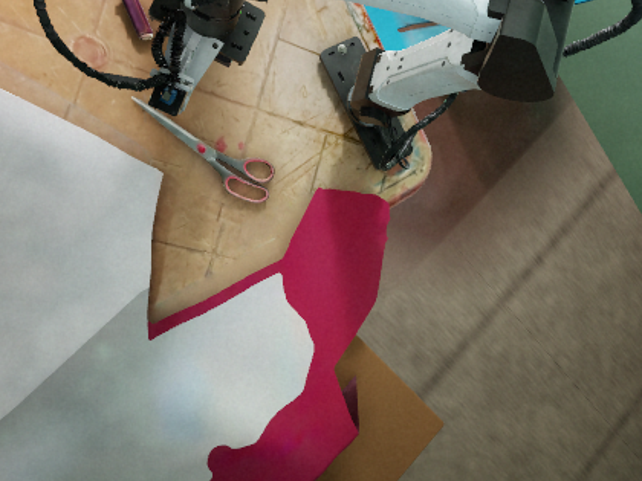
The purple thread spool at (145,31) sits 25.6 in from the camera.
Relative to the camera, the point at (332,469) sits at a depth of 41.8 in.
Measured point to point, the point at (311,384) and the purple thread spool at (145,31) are 20.7 in apart.
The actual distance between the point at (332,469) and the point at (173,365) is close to 21.3 in.
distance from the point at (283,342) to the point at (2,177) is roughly 15.7 in
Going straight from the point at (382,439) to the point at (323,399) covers 18.2 in.
